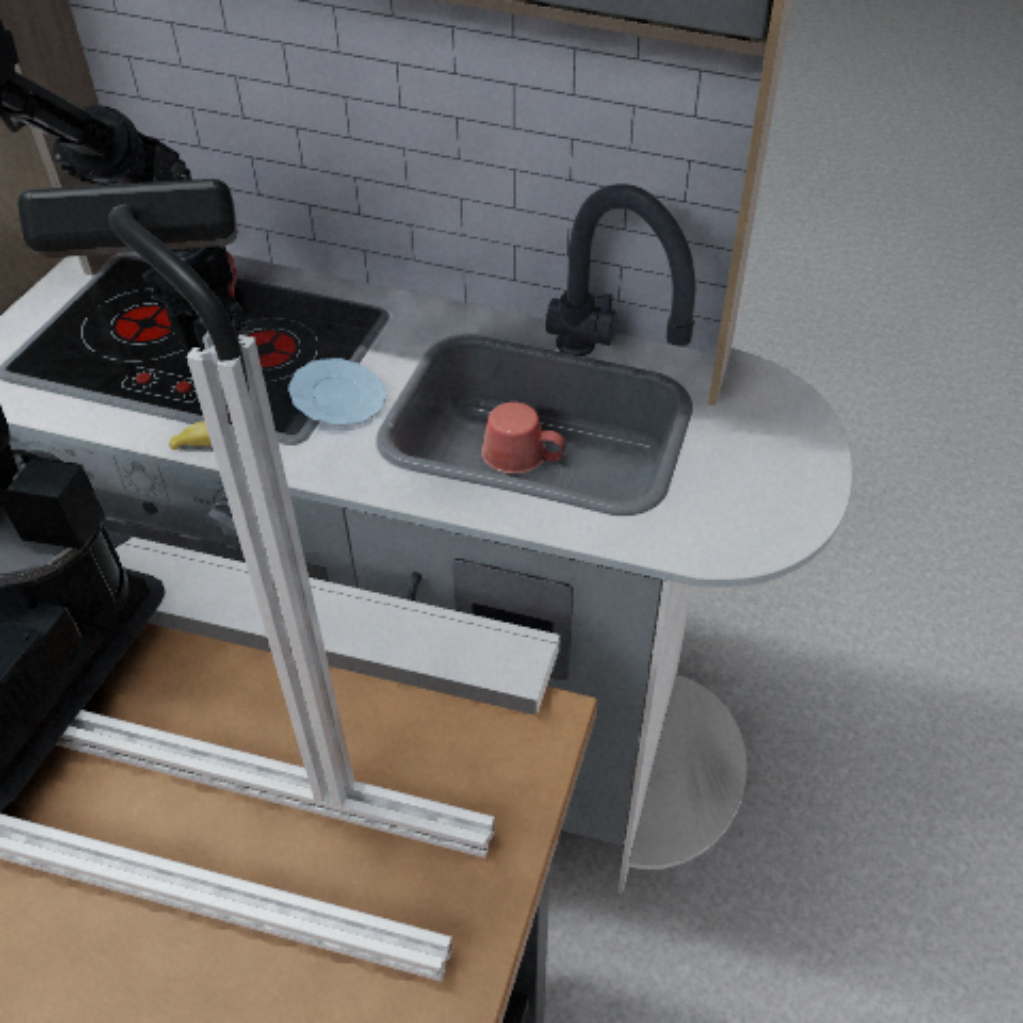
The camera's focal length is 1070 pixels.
width of the light blue plate seen at (333, 382) in scene (centimetres) ... 7.8
grip width for the red cup seen at (527, 448) (centimetres) ... 6.8
